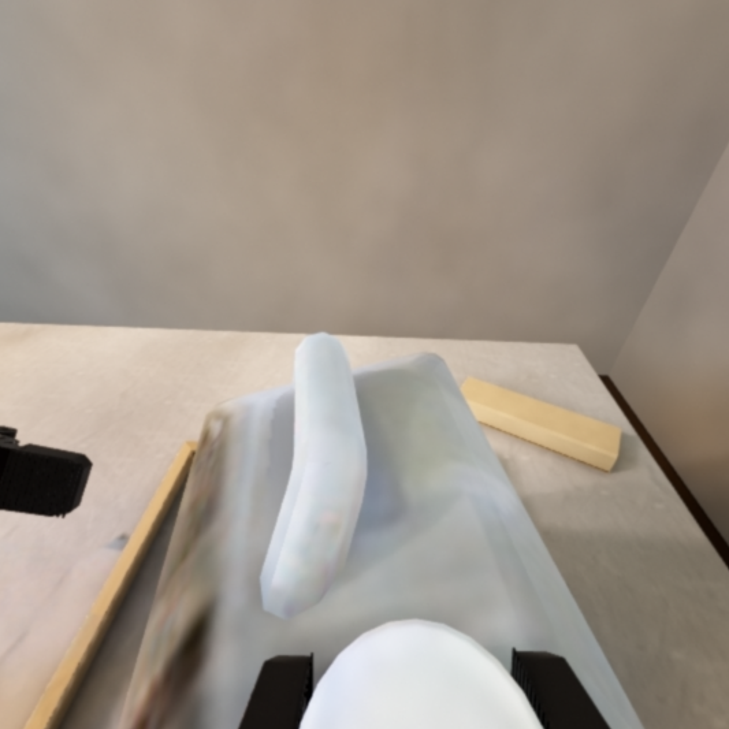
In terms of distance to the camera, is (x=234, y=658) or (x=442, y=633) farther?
(x=234, y=658)

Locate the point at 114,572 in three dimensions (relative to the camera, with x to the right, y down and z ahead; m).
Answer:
(-0.193, 0.165, 0.274)

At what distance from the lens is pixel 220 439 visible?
5.51 inches

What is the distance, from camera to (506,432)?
0.408 m

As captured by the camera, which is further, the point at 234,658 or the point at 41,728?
the point at 41,728

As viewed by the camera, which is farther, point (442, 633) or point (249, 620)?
point (249, 620)

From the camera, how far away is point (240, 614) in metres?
0.085

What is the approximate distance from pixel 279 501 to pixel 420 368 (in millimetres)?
88

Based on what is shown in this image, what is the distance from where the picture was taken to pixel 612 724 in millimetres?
73

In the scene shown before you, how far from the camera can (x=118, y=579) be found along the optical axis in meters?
0.270

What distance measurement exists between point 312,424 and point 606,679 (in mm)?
98

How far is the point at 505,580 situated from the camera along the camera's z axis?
90mm

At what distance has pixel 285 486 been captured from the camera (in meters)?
0.115

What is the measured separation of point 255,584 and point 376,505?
0.128ft

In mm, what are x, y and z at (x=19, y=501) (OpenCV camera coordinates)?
(-99, 41, 104)

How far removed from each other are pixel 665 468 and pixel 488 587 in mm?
1724

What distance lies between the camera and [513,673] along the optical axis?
0.062m
